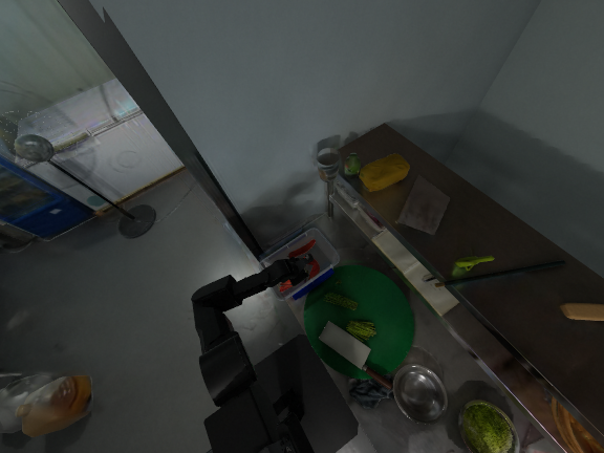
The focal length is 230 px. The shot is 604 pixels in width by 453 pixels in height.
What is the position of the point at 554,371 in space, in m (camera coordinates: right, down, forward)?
(0.602, 0.351, 0.580)

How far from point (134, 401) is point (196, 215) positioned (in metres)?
1.621

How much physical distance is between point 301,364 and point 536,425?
3.567 feet

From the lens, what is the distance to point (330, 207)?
1270 millimetres

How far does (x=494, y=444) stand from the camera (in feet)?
2.656

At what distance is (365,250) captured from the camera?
1251 mm

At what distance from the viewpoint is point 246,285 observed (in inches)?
32.84

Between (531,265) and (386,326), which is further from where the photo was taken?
(386,326)

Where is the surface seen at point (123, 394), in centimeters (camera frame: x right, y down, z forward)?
(-136.7, 128.8, 172.5)

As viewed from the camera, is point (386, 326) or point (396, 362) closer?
point (396, 362)

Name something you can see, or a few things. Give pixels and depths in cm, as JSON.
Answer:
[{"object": "flat grey sheet", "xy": [425, 207], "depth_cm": 82.7}, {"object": "green cutting board", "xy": [397, 317], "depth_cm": 101.6}, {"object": "yellow packet", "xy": [389, 172], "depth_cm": 83.7}, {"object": "empty steel bowl", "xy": [414, 394], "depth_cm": 93.6}, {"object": "chopped greens", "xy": [482, 431], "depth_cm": 82.9}, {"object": "silver cleaver", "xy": [356, 352], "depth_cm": 95.8}]

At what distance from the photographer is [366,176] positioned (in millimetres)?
845

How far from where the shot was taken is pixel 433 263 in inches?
28.89

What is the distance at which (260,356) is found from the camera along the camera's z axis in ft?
5.771

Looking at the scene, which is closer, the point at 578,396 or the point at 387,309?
the point at 578,396

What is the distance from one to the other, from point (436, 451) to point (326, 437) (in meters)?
0.686

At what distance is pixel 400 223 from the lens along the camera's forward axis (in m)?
0.811

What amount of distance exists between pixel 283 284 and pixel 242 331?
952mm
